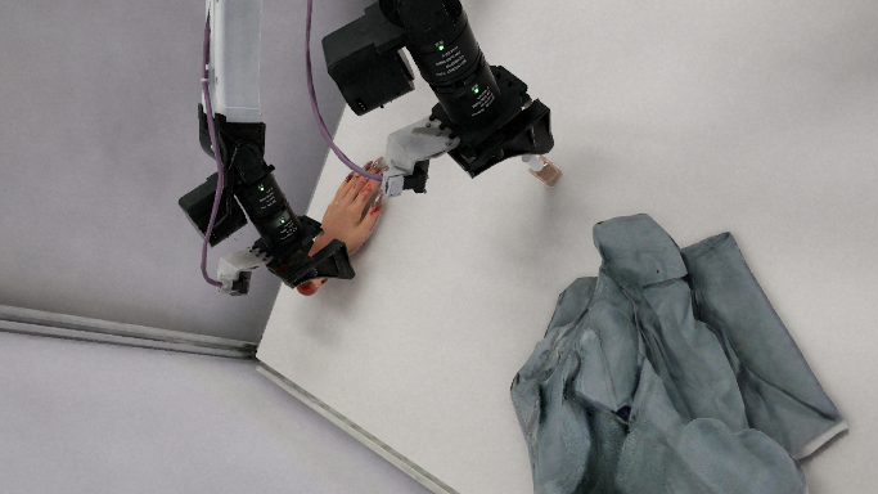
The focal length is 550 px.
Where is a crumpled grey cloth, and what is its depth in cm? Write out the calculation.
Location: (653, 414)
Endpoints: (533, 487), (789, 332)
Size in pixels = √((789 - 533)² + (487 - 332)²) = 299 px
Physical size ≈ 28.2 cm
Depth = focal length · physical size / size in pixels = 550 · 28.2 / 299 = 51.9 cm
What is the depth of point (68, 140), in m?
0.77
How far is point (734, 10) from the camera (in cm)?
60.4
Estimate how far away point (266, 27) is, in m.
0.94
